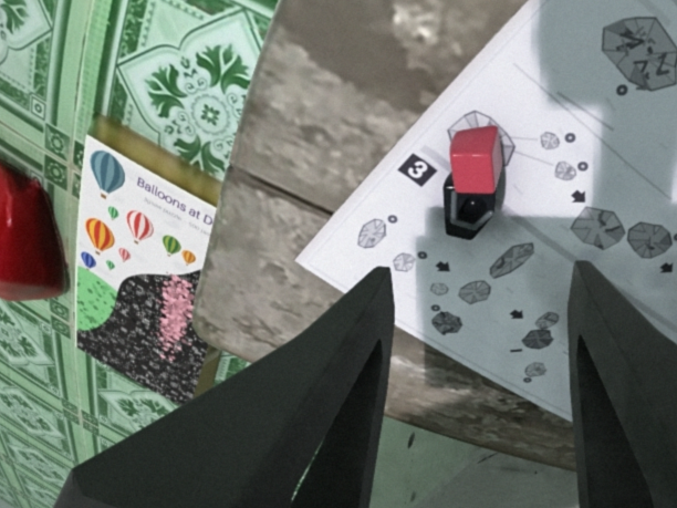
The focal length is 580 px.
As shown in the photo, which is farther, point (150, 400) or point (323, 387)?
point (150, 400)

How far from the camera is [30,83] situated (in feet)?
1.813

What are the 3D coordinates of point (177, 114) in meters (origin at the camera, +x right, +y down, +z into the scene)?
(-0.155, -0.123, 0.520)

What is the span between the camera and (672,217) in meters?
0.138

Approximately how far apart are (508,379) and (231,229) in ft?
0.346

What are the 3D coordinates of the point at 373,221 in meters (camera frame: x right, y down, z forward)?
(0.010, -0.009, 0.164)

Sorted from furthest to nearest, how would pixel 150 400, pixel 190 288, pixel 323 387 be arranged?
pixel 150 400, pixel 190 288, pixel 323 387

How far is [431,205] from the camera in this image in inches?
6.10

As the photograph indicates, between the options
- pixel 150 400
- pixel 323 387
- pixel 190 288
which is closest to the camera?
pixel 323 387

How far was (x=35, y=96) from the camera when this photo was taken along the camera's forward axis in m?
0.561

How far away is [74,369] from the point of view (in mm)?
894

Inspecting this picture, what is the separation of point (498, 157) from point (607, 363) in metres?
0.071

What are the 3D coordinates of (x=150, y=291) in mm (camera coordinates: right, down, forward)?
(-211, 47, 632)

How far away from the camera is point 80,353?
2.800 ft

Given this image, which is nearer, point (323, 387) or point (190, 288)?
point (323, 387)

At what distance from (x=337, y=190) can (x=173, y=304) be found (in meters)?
0.512

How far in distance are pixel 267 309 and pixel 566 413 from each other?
0.115 meters

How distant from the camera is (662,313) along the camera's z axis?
0.523 feet

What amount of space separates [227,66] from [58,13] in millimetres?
196

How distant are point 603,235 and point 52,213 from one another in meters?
0.674

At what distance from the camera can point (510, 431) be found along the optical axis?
0.217 m

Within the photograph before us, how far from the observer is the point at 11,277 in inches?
24.68
